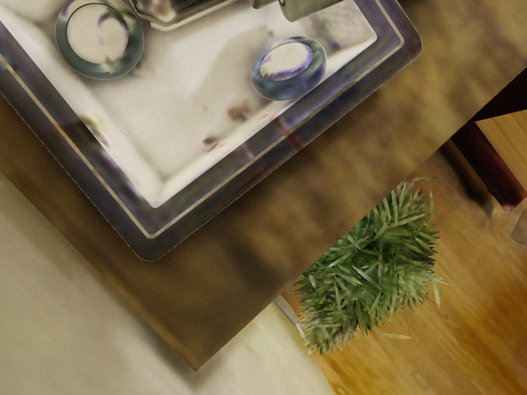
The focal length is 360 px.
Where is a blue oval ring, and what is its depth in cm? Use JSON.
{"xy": [286, 70], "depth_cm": 15.9}
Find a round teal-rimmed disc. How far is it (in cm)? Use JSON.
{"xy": [101, 26], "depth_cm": 15.8}
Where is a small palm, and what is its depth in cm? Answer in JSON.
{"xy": [348, 258], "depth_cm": 60.0}
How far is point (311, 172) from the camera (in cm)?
19.0
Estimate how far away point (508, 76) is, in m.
0.205
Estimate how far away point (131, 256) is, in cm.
17.8
